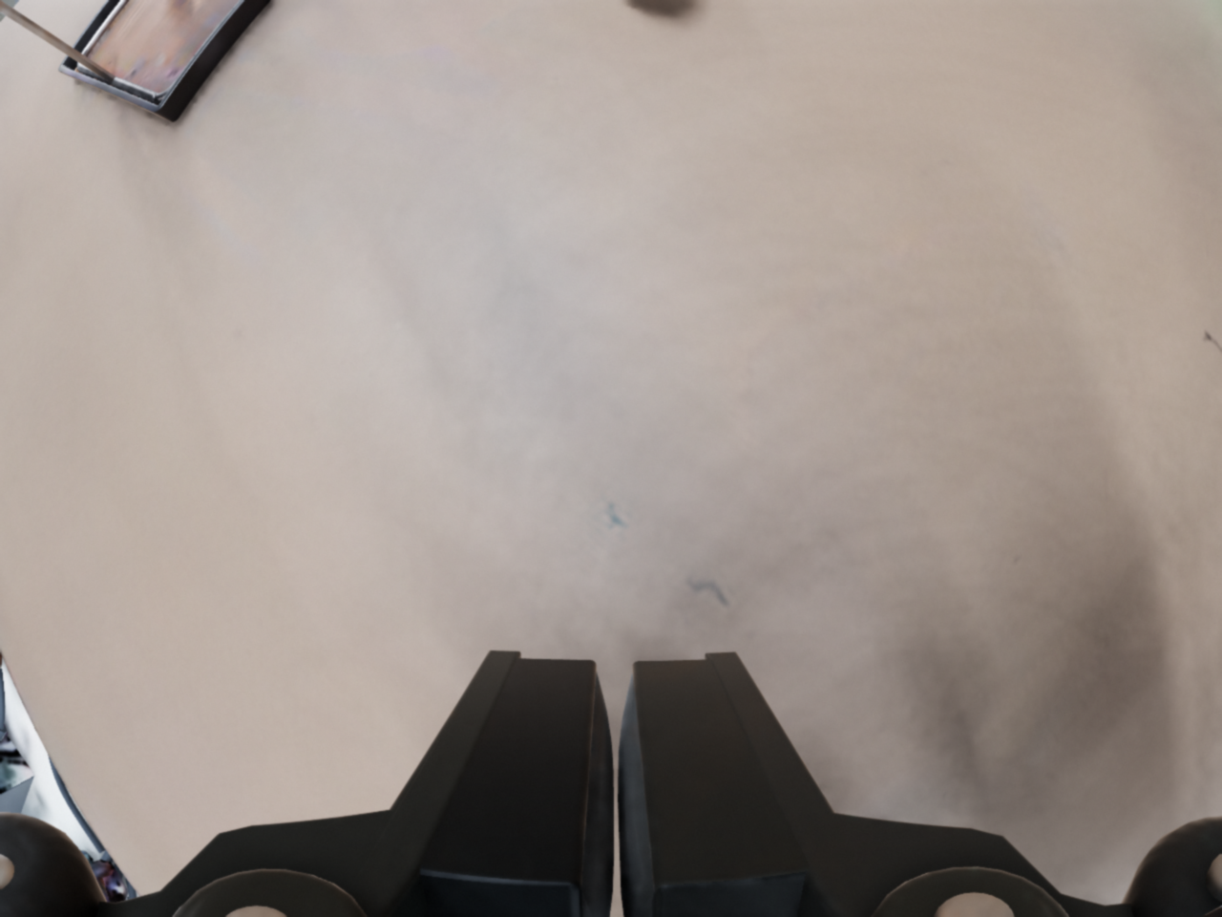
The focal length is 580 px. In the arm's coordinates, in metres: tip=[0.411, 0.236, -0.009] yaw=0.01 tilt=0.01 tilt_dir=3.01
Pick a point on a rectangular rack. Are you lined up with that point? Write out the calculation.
Rectangular rack: pixel (169, 63)
Going straight down, the gripper lands at: (617, 585)
Offset right in the picture ≈ -0.199 m
Offset up in the picture ≈ 0.213 m
Picture right, in the arm's axes = (cos(yaw), sin(yaw)) = (cos(0.01), sin(0.01)) = (1.000, 0.010)
Picture up, in the arm's axes = (-sin(yaw), cos(yaw)) = (-0.010, 1.000)
Move = offset right · picture right + offset up · picture up = -0.199 · (1.000, 0.010) + 0.213 · (-0.010, 1.000) = (-0.201, 0.211) m
New position = tip + move = (0.411, 0.236) + (-0.201, 0.211) = (0.210, 0.447) m
Distance to move = √((-0.201)² + 0.211²) = 0.291 m
Lined up (within 0.02 m)? 0.291 ≥ 0.02, so no
